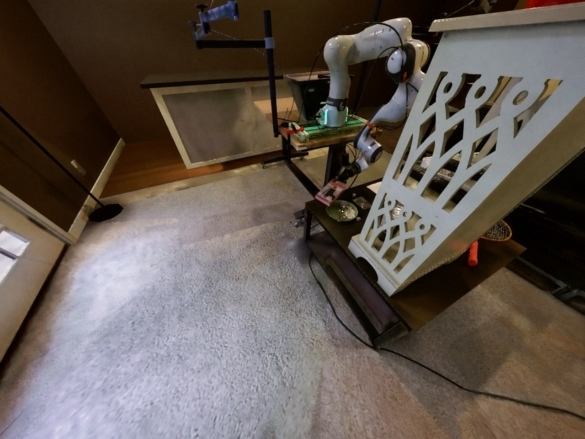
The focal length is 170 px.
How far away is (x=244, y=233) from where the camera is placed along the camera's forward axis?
56.75 inches

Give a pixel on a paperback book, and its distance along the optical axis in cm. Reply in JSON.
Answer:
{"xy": [326, 193], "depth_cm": 101.4}

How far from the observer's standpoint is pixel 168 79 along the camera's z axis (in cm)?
168.5

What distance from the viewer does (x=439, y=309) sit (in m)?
0.649

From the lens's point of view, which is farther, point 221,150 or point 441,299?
point 221,150

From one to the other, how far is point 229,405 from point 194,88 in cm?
252.5

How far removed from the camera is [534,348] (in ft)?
2.838

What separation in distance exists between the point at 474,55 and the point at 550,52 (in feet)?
0.310

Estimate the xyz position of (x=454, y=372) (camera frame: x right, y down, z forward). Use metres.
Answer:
(0.760, 0.718, 0.809)

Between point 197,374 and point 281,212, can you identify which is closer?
point 197,374

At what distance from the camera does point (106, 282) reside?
1143 mm

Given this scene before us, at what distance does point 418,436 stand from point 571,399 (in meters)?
0.709

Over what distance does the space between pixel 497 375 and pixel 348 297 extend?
27.96 inches

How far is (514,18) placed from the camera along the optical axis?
0.825ft

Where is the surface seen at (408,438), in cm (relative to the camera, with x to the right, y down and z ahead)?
(45.5, 85.6, 67.4)

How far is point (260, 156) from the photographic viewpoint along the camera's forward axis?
2499 millimetres

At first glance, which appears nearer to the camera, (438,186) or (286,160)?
(438,186)

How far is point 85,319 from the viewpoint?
98.4 centimetres
